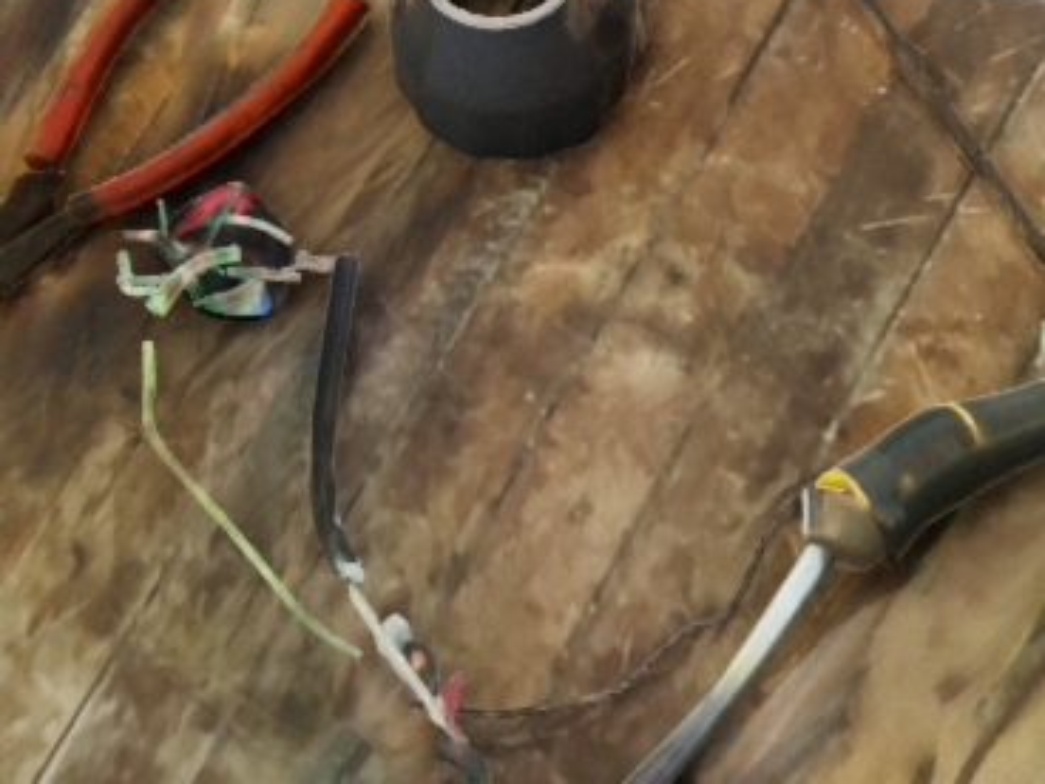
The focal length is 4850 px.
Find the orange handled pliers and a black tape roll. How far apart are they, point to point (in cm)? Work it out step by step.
Orange handled pliers: at (339, 12), depth ≈ 156.2 cm
Black tape roll: at (501, 100), depth ≈ 152.7 cm
Gap in the image plane ≈ 6.2 cm
Depth gap = 156.2 - 152.7 = 3.5 cm
Total distance = sqrt(gap in the image plane^2 + depth gap^2) = sqrt(6.2^2 + 3.5^2) = 7.1 cm
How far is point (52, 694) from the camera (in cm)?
144.5
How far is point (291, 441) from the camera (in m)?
1.492
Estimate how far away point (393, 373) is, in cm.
150.5
